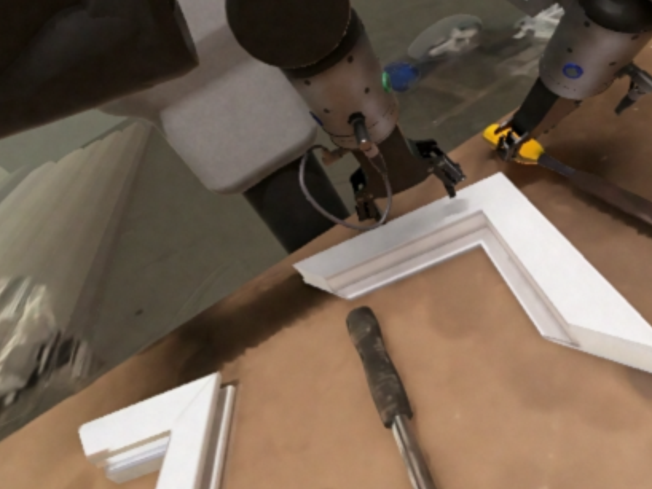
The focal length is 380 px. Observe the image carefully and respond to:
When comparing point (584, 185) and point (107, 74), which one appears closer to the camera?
point (107, 74)

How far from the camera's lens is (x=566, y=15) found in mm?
232

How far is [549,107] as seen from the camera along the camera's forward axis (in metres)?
0.31

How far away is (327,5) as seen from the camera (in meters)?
0.16

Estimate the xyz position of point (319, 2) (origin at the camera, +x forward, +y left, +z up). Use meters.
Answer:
(0.159, 0.002, 0.112)

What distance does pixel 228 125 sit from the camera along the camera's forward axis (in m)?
0.45

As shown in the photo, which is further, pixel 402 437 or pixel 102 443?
pixel 102 443

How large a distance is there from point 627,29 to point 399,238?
26.9cm

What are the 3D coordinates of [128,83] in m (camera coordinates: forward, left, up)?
(0.178, 0.095, 0.080)

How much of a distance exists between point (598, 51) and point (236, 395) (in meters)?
0.45

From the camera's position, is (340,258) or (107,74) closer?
(107,74)

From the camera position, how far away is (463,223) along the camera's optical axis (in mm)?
406

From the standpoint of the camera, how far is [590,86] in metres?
0.26

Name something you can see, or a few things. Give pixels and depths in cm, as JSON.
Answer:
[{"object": "mallet", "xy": [397, 408], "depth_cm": 31.7}, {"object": "yellow handled chisel", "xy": [633, 204], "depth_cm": 32.5}]

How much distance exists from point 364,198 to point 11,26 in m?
0.27

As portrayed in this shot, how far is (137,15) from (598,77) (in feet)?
0.97

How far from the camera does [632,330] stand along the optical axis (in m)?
0.26

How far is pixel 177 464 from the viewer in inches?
14.58
